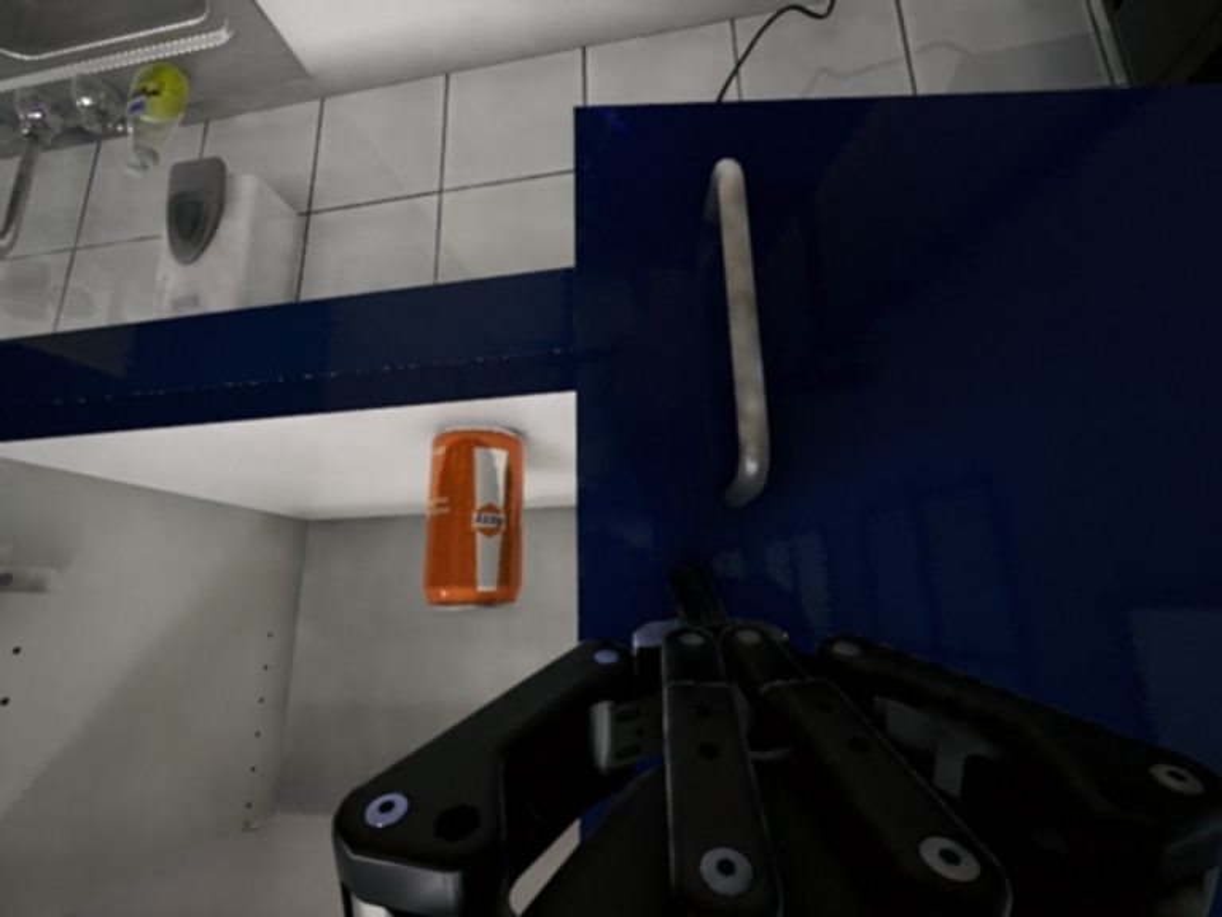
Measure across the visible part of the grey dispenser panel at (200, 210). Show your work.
True size ≈ 7.4 cm
Edges: (165, 206), (222, 213)
Size in pixels = √((222 − 165)² + (213 − 206)²) = 57 px
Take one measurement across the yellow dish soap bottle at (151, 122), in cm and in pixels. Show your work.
True size ≈ 16.3 cm
Edges: (137, 177), (166, 64)
Size in pixels = √((166 − 137)² + (177 − 64)²) = 117 px
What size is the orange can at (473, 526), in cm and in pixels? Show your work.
True size ≈ 10.3 cm
Edges: (472, 608), (475, 425)
Size in pixels = √((475 − 472)² + (608 − 425)²) = 183 px
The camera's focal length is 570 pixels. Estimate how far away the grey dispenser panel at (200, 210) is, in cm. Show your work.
Distance from the camera = focal length × true size ÷ size in pixels = 570 × 7.4 ÷ 57 = 74.0 cm
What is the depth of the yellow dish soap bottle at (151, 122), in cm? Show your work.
Distance from the camera = focal length × true size ÷ size in pixels = 570 × 16.3 ÷ 117 = 79.4 cm
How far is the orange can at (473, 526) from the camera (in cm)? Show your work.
Distance from the camera = focal length × true size ÷ size in pixels = 570 × 10.3 ÷ 183 = 32.1 cm
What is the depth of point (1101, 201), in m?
0.201
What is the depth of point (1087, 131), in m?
0.209
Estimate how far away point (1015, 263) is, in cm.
19.6
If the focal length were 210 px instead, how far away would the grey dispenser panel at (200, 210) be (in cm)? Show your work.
Distance from the camera = focal length × true size ÷ size in pixels = 210 × 7.4 ÷ 57 = 27.3 cm
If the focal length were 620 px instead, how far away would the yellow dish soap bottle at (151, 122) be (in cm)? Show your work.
Distance from the camera = focal length × true size ÷ size in pixels = 620 × 16.3 ÷ 117 = 86.4 cm
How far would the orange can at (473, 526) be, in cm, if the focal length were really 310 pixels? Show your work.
Distance from the camera = focal length × true size ÷ size in pixels = 310 × 10.3 ÷ 183 = 17.4 cm
